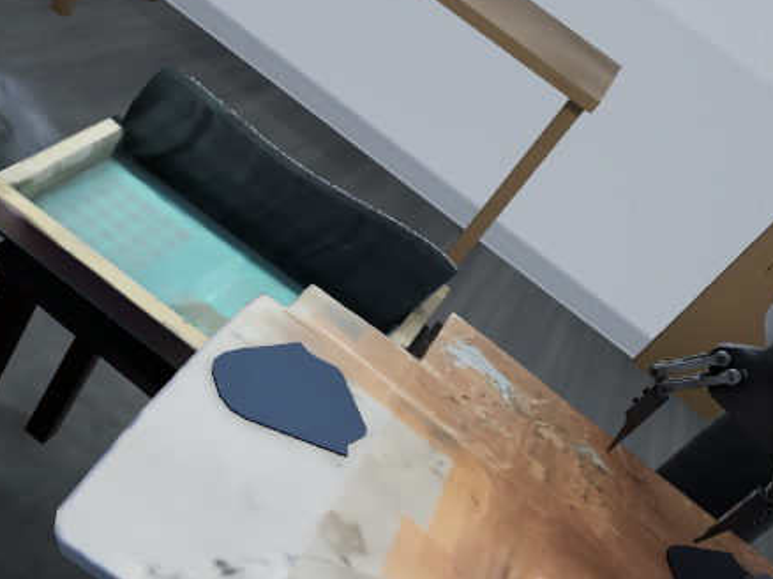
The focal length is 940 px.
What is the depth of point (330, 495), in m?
0.632
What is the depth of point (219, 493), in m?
0.583
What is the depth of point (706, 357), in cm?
64.4
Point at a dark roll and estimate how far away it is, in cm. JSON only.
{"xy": [152, 110], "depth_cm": 122.1}
